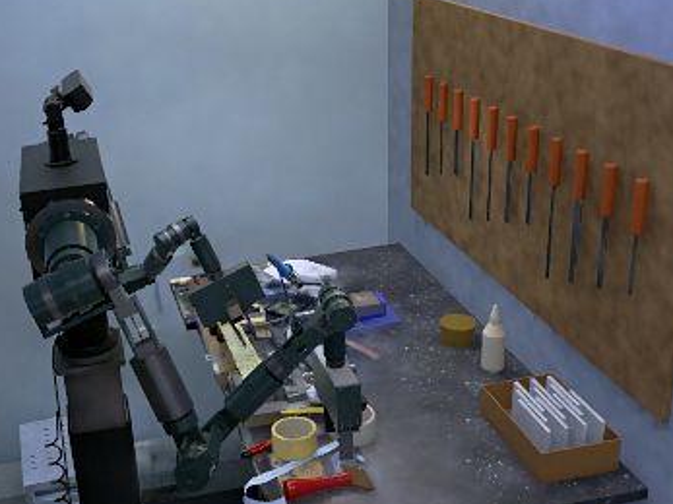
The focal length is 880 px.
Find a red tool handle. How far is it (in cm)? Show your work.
Position in the image: (291, 485)
Opposite edges: (283, 490), (352, 481)
Apparent size = √((352 − 283)² + (490 − 481)²) = 70 px
Physical size ≈ 13.5 cm
Depth = focal length × physical size / apparent size = 880 × 13.5 / 70 = 169.7 cm
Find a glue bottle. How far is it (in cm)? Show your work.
Position in the image: (497, 332)
Opposite edges: (491, 371), (497, 306)
Apparent size = √((497 − 491)² + (371 − 306)²) = 65 px
Physical size ≈ 15.4 cm
Depth = focal length × physical size / apparent size = 880 × 15.4 / 65 = 208.5 cm
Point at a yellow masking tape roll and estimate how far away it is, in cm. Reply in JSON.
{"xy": [297, 450], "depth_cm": 172.3}
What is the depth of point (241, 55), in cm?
259.9
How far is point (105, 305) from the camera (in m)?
1.42
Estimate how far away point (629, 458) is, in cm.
170.9
